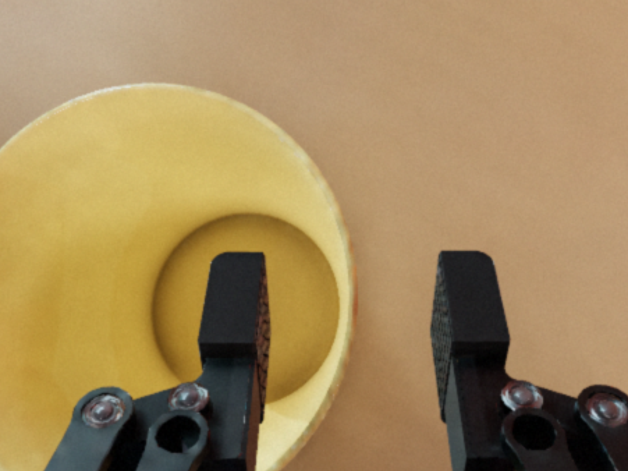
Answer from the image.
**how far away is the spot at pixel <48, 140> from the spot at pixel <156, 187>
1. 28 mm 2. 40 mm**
2

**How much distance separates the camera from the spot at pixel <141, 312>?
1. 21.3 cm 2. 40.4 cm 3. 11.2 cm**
1

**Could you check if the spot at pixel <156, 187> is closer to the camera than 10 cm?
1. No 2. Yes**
1

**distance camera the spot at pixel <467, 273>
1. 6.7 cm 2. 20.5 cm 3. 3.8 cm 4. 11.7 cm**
4

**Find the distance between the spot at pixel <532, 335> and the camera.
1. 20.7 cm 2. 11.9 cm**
1

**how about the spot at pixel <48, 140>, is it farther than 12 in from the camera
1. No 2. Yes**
1

